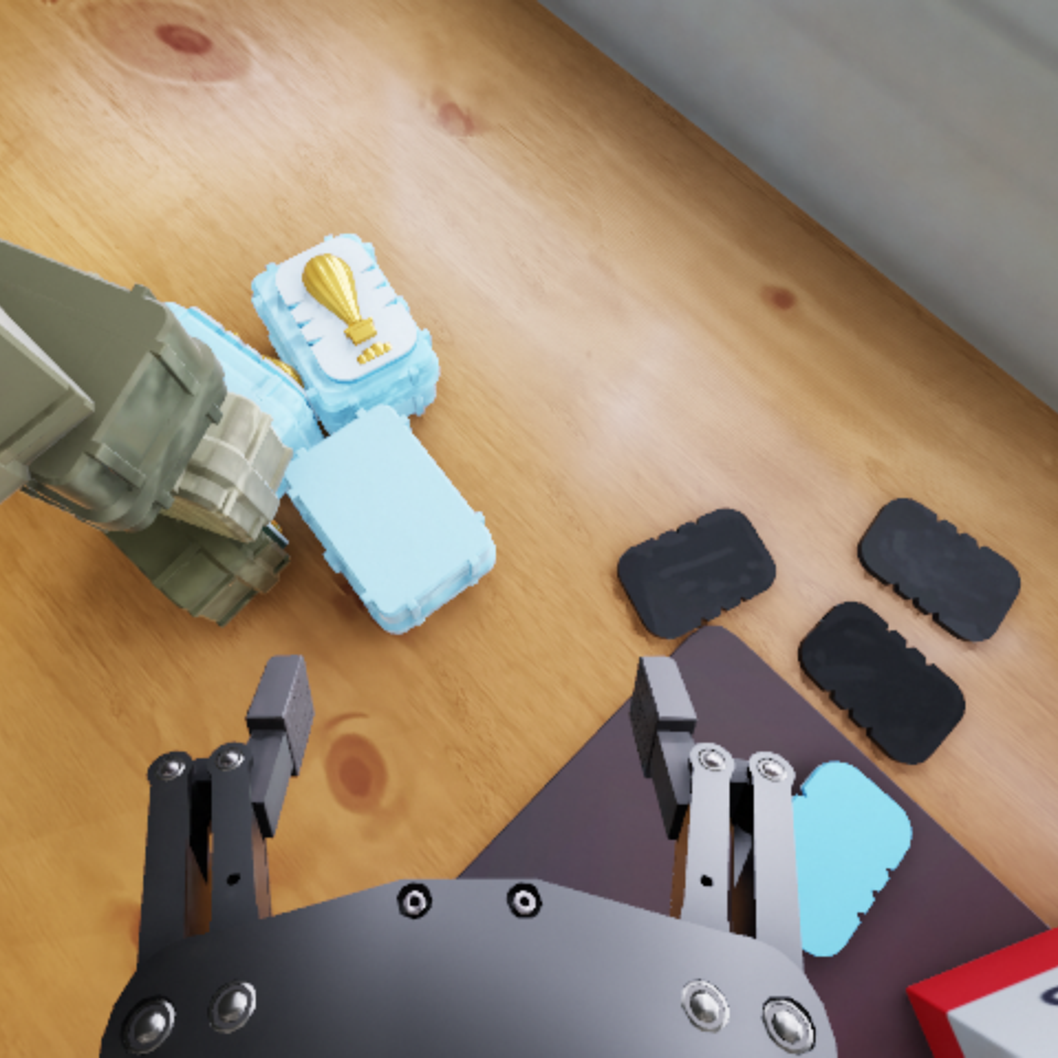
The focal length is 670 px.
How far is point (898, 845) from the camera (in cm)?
30.9
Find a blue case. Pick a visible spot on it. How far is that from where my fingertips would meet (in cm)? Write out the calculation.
Where the fingertips would meet: at (471, 689), depth ≈ 14.6 cm
Blue case: at (366, 481), depth ≈ 31.7 cm
Ahead = object depth − fingertip depth = 31.7 − 14.6 = 17.1 cm
Right of the fingertips ≈ -5.0 cm
Down from the fingertips ≈ -5.7 cm
Distance = √(ahead² + right² + down²) = √(17.1² + (-5.0)² + (-5.7)²) = 18.7 cm
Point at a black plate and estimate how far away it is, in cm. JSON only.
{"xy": [931, 545], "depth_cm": 36.1}
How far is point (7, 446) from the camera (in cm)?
16.8
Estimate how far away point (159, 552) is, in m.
0.30
